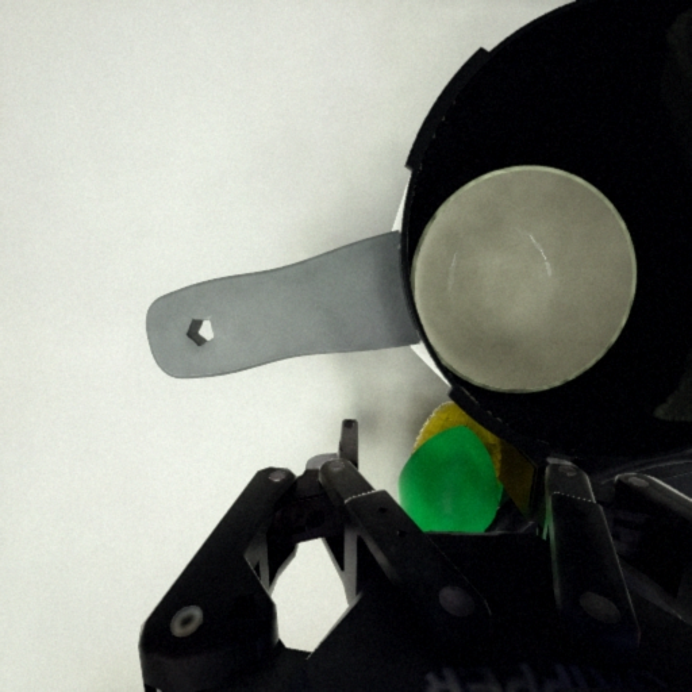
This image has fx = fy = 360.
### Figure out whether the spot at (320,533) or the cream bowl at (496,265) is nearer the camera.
spot at (320,533)

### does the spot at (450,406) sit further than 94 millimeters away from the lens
yes

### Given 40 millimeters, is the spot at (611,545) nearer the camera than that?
no

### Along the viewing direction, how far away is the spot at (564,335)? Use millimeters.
151

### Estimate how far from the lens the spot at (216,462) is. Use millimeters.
181

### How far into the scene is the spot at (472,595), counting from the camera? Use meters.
0.067

